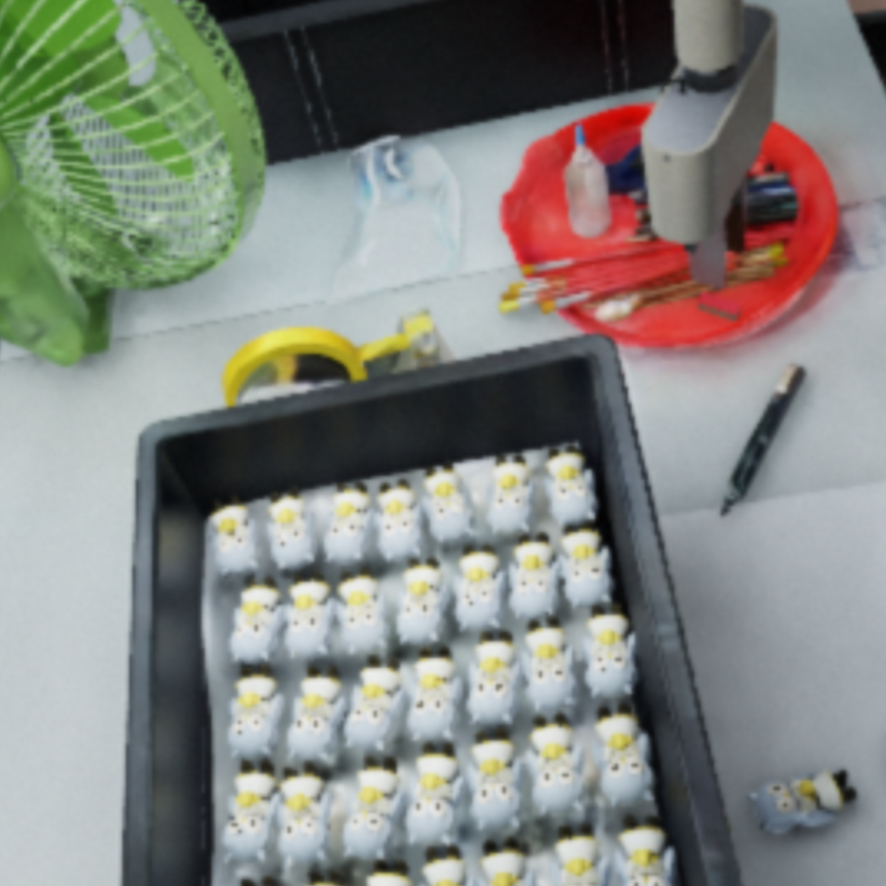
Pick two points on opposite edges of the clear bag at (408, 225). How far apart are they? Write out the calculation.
Actual size ~ 9.4 cm
Edges: (354, 218), (459, 233)
Size in the image = sqrt((459 - 354)**2 + (233 - 218)**2) = 106 px
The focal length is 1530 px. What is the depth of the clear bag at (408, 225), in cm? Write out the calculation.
Distance from the camera = focal length * actual size / size in the image = 1530 * 9.4 / 106 = 135.7 cm
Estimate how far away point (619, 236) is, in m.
1.252
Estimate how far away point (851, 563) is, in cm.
102.5
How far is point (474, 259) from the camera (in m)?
1.271
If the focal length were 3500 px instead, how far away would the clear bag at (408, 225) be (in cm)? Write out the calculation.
Distance from the camera = focal length * actual size / size in the image = 3500 * 9.4 / 106 = 310.4 cm
